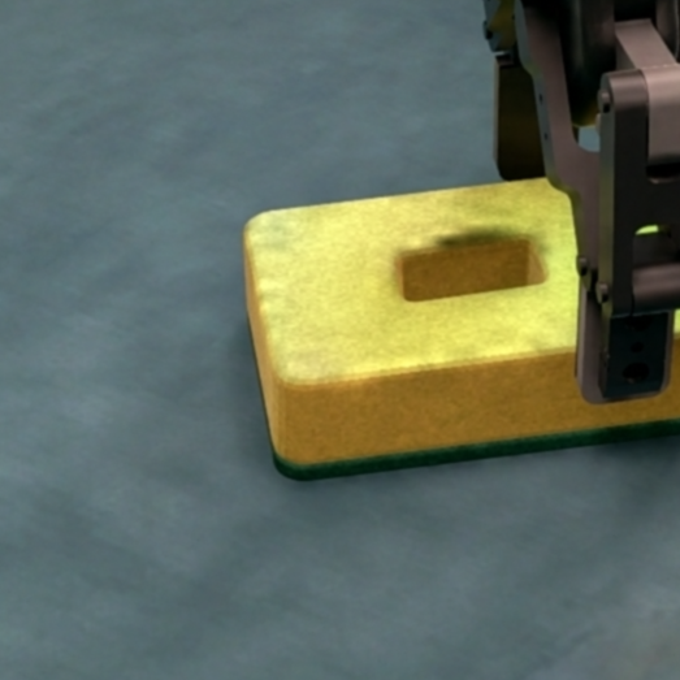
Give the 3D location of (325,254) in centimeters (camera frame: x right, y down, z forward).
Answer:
(-0.4, -2.2, 62.2)

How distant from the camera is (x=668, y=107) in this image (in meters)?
0.51

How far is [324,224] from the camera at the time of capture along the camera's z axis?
0.63 m

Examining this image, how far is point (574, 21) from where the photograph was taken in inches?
21.20

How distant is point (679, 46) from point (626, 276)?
6.0 centimetres

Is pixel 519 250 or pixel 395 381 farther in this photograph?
pixel 519 250

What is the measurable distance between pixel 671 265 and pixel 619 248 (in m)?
0.02

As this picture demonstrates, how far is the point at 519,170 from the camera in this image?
2.145ft

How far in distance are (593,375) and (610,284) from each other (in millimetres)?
52

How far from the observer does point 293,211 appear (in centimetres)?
63.6

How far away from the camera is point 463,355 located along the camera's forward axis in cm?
59.0

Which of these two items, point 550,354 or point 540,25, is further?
point 550,354

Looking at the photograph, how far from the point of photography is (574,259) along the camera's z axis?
24.33 inches

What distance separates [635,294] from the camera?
0.53 metres

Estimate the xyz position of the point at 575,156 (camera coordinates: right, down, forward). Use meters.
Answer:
(0.054, -0.042, 0.550)

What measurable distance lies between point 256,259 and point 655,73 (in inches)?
5.77

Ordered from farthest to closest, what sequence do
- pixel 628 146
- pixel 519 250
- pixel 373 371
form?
pixel 519 250
pixel 373 371
pixel 628 146

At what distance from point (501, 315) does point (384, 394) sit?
37mm

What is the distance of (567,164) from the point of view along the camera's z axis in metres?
0.55

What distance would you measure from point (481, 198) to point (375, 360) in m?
0.07

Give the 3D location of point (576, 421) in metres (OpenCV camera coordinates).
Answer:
(0.059, 0.020, 0.605)

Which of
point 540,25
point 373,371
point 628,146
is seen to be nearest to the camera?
point 628,146

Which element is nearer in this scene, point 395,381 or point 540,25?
point 540,25
